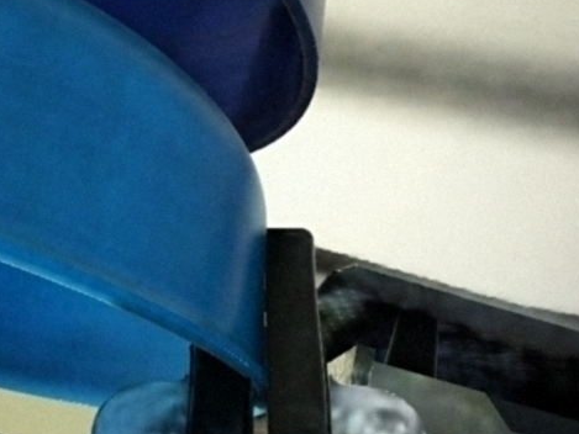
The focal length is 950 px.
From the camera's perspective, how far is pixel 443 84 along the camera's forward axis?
0.811 feet

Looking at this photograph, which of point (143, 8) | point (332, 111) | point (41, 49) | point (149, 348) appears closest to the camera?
point (41, 49)

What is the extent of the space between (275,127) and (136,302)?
0.088 meters

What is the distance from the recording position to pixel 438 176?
0.971ft

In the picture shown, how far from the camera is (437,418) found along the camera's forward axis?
0.383 metres

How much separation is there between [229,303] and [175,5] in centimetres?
12.1

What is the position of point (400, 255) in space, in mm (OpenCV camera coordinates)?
(42, 15, 362)

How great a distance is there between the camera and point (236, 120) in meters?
0.195

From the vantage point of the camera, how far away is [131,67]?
0.353 feet

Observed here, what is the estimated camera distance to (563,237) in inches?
12.51

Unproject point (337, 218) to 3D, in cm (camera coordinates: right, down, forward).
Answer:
(1.7, 0.1, 34.2)

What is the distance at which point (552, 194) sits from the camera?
291 mm

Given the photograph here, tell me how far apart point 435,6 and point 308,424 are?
132 mm

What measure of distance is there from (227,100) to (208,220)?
91mm

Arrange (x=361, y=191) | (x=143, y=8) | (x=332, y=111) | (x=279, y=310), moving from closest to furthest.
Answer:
(x=279, y=310), (x=143, y=8), (x=332, y=111), (x=361, y=191)

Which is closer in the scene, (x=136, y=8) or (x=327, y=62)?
(x=136, y=8)

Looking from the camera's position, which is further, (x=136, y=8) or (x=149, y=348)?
(x=136, y=8)

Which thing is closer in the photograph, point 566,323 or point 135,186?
point 135,186

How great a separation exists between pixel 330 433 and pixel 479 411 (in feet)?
0.947

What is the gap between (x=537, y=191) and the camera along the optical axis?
292mm

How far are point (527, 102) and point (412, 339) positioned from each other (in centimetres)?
17.8

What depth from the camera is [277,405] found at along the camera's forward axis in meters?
0.114

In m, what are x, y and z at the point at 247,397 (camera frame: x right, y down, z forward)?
(-0.005, 0.022, 0.115)
